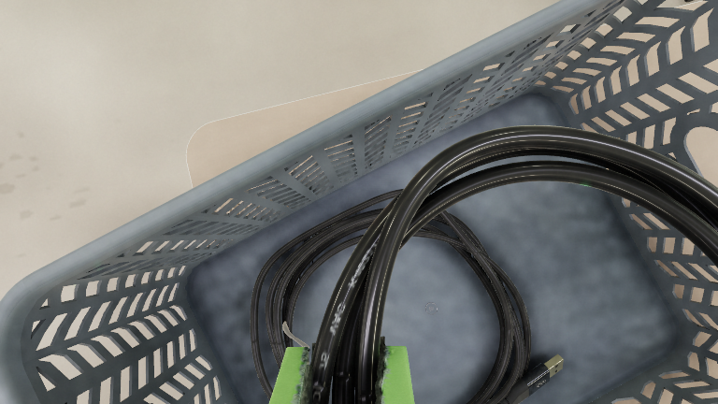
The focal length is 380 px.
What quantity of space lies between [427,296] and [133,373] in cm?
17.3

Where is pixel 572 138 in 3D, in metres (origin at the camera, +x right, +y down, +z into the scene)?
(0.058, -0.017, 0.102)

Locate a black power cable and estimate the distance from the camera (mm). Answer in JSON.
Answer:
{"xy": [688, 211], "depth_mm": 103}

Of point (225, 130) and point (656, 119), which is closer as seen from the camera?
point (656, 119)

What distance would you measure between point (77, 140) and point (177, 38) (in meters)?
0.441

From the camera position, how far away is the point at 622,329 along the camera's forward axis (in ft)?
0.841

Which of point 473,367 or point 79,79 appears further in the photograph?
point 79,79

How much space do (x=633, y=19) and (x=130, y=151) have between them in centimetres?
130.2

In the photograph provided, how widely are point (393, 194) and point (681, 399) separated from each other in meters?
0.203

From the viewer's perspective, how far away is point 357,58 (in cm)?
119.0

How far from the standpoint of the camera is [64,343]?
0.154 metres

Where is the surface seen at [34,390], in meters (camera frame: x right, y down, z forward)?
(-0.115, 0.067, 0.135)

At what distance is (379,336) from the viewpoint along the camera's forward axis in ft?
0.322

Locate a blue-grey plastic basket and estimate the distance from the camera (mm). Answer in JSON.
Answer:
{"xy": [298, 206], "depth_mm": 244}

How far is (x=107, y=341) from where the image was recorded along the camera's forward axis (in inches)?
44.99

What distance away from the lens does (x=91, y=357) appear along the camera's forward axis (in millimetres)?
1140

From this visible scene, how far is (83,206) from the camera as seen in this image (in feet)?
3.822

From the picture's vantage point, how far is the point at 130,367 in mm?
181

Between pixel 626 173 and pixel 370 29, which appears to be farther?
pixel 370 29
